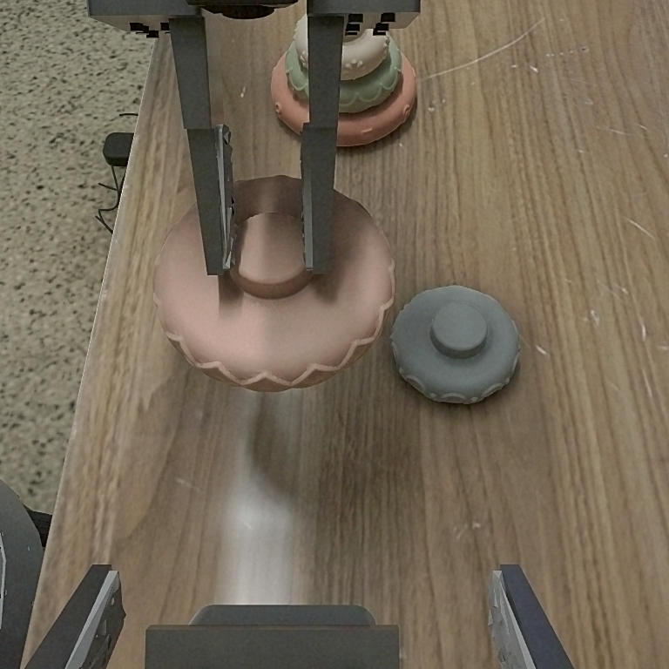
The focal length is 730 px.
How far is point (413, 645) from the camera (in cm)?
29.8
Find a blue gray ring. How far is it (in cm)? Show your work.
Position in the image: (465, 356)
Opposite edges: (394, 324), (515, 366)
Size in the image = √((515 - 394)² + (366 - 324)²) = 128 px
Physical size ≈ 6.0 cm
Distance = focal length × physical size / size in the image = 730 × 6.0 / 128 = 34.2 cm
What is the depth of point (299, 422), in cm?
34.4
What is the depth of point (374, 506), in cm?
32.5
